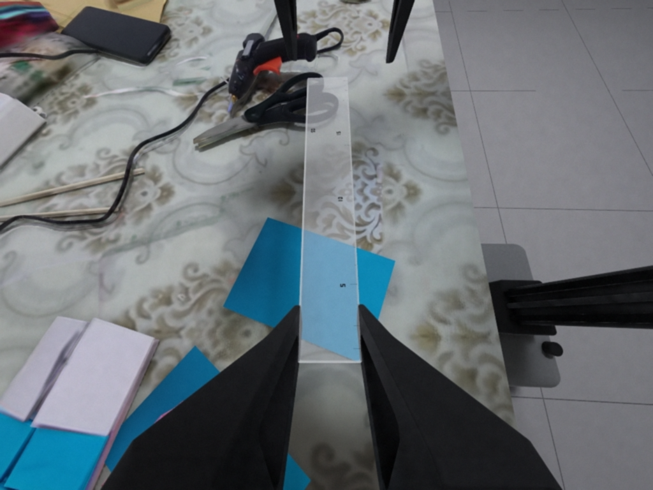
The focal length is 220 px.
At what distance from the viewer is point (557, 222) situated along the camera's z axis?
102.6 centimetres

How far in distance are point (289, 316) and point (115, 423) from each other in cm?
22.0

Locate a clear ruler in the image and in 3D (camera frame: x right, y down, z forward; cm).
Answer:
(326, 272), at (0.0, 1.5, 11.3)

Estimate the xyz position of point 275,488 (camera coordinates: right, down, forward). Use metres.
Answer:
(-0.016, 0.078, 0.069)

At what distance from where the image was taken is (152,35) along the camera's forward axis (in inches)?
13.65

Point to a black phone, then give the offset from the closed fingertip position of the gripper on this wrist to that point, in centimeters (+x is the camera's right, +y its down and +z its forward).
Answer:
(122, 30), offset (-33.4, -38.5, 23.7)

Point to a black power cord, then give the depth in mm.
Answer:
[120,191], 254 mm

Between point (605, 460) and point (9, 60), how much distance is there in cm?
178.3

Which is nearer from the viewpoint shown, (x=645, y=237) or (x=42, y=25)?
(x=42, y=25)

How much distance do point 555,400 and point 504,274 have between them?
1.747 feet

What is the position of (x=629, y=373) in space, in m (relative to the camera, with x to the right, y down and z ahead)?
(1.161, 0.492, 0.824)

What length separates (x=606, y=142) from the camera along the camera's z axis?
116.3 cm

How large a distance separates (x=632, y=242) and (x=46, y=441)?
1819 mm

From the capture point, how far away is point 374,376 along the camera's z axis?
91mm

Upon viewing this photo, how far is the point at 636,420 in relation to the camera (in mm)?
777

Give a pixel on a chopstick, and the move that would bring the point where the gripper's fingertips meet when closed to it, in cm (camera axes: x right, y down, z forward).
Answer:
(81, 212), offset (-29.0, -7.5, 14.0)

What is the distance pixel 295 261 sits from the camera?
22.8 cm

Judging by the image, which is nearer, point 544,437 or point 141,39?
point 141,39

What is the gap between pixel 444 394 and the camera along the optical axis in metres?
0.049

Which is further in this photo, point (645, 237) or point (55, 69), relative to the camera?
point (645, 237)

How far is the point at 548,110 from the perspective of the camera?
124.7 centimetres

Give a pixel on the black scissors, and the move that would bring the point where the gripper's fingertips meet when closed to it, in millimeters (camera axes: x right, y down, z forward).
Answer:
[232,126], offset (-124, -191, 167)
